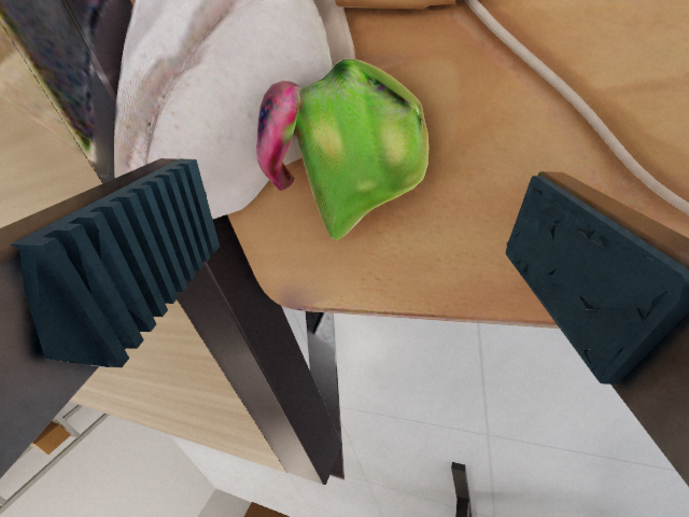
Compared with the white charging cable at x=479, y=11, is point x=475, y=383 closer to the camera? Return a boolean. false
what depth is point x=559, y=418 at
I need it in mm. approximately 1131 mm
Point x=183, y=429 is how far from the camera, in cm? approximately 40.2 cm
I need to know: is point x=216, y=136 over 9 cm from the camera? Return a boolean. true
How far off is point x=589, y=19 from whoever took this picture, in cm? approximately 9.1 cm
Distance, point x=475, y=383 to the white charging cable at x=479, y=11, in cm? approximately 136.7 cm
